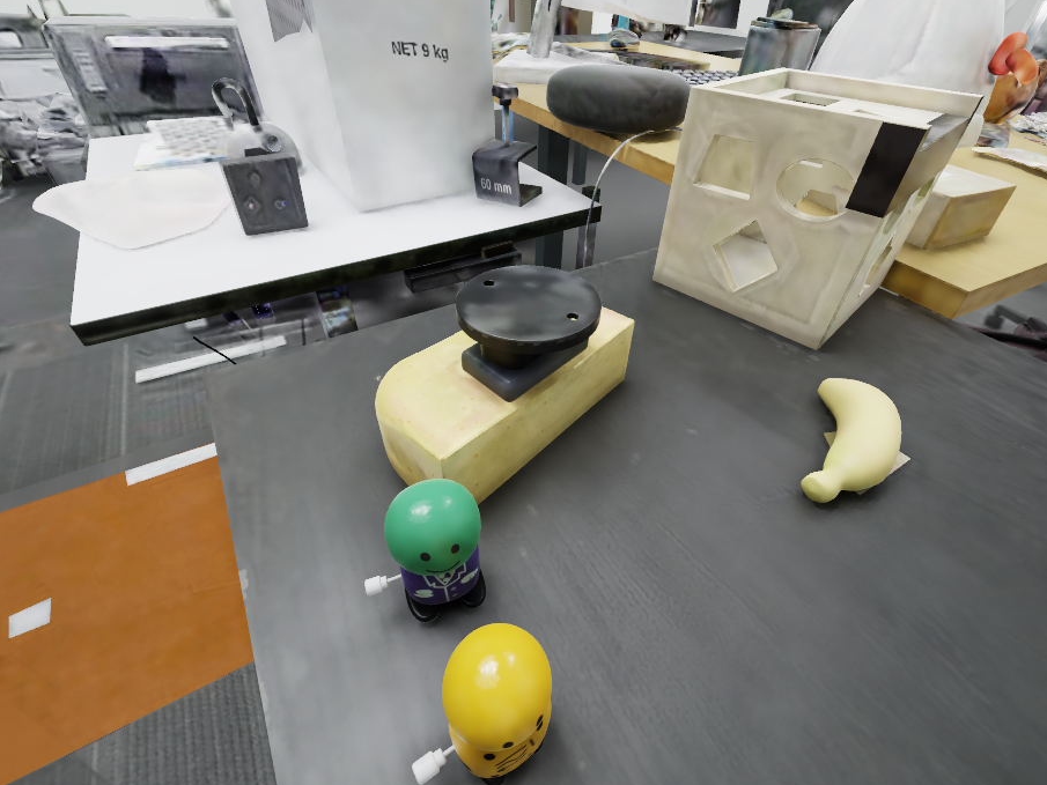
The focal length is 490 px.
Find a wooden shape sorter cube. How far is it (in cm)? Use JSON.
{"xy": [774, 257], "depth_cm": 33.4}
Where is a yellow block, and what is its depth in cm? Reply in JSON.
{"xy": [470, 405], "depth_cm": 22.4}
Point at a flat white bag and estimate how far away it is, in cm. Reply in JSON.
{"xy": [123, 221], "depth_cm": 67.4}
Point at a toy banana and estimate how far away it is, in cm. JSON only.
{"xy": [880, 439], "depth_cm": 24.4}
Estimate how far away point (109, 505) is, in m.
1.109
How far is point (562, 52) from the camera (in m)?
1.025
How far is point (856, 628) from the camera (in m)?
0.198
